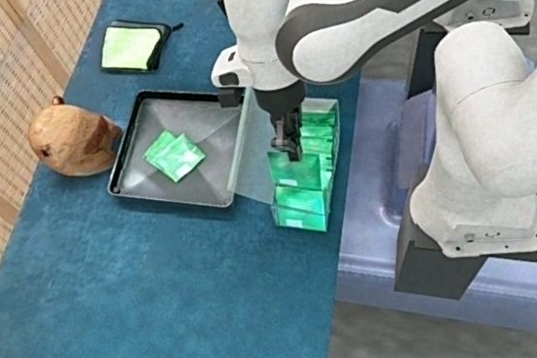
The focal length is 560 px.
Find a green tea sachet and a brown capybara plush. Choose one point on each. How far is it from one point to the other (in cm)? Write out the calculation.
Green tea sachet: at (308, 174), depth ~ 92.6 cm
Brown capybara plush: at (88, 153), depth ~ 119.4 cm
Gap in the image plane ~ 41.7 cm
Depth gap = 119.4 - 92.6 = 26.8 cm
Total distance = sqrt(gap in the image plane**2 + depth gap**2) = sqrt(41.7**2 + 26.8**2) = 49.6 cm
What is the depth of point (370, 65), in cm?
208.7
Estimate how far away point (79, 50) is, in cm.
211.5
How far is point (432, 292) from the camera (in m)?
1.260
